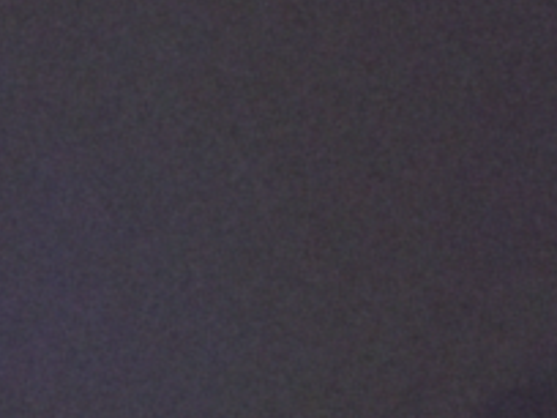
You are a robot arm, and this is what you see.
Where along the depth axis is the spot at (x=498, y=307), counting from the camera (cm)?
About 13.8 centimetres from the camera.
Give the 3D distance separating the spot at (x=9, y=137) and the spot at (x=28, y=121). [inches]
Straight line: 0.2 inches.
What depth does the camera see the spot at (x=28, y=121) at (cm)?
15.0 centimetres from the camera.
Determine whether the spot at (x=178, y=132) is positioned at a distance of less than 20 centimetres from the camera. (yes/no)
yes
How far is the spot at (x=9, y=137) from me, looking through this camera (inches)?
Depth: 5.9 inches.
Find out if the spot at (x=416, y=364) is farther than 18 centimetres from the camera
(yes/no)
no
